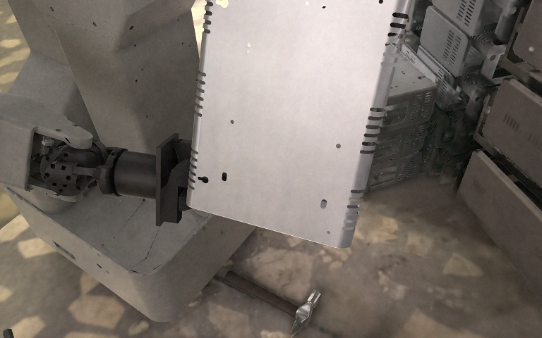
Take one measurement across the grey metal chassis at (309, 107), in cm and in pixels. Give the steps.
Actual size ≈ 19.4 cm
Edges: (198, 81), (380, 125)
Size in the image = √((380 - 198)² + (125 - 81)²) = 187 px
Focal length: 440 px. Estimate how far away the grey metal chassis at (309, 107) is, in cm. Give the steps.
Depth = focal length × actual size / size in the image = 440 × 19.4 / 187 = 45.6 cm
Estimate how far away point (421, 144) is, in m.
1.207
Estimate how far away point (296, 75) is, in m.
0.409
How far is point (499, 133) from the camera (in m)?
0.916
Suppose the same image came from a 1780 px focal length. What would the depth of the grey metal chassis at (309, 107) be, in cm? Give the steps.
Depth = focal length × actual size / size in the image = 1780 × 19.4 / 187 = 184.7 cm
